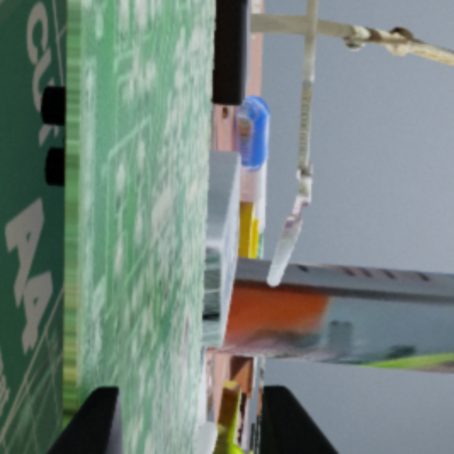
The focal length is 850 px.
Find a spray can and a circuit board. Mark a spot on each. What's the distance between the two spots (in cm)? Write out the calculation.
Spray can: at (334, 317), depth ≈ 37.9 cm
Circuit board: at (123, 97), depth ≈ 11.2 cm
Offset in the image plane ≈ 10.7 cm
Depth offset = 37.9 - 11.2 = 26.7 cm
Distance = √(offset in the image plane² + depth offset²) = √(10.7² + 26.7²) = 28.8 cm
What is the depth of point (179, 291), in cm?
17.9
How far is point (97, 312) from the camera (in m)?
0.105
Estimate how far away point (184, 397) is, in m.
0.199
